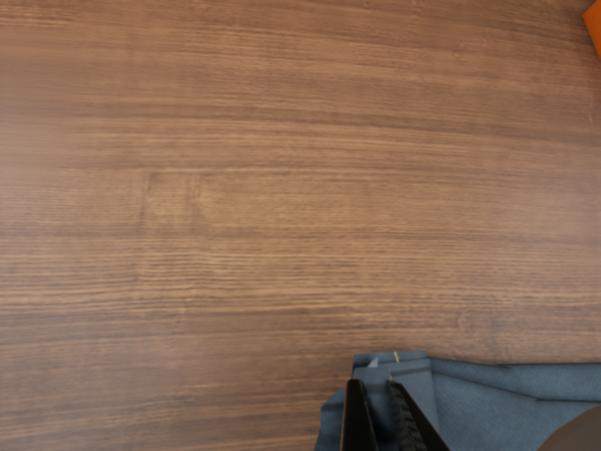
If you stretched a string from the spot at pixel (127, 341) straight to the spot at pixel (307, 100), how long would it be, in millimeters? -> 230mm
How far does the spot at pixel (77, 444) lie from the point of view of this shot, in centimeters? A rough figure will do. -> 22cm
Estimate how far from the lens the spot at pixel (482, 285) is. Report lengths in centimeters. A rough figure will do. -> 30cm
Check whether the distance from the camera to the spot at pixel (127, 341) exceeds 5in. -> yes
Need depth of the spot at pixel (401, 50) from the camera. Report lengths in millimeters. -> 365mm
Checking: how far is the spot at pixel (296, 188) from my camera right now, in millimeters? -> 299mm
